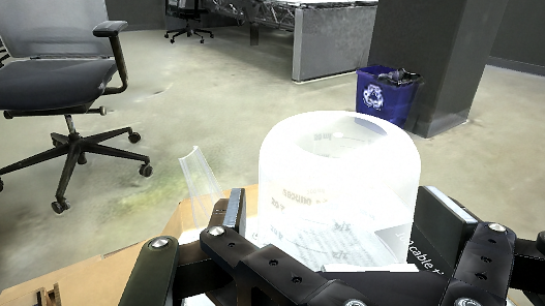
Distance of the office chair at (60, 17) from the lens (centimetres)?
148.3
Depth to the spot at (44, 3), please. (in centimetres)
145.0
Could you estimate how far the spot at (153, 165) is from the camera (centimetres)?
173.8
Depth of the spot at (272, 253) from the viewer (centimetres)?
9.3
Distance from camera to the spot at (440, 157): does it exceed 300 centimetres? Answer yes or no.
No
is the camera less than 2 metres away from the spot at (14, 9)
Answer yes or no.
Yes
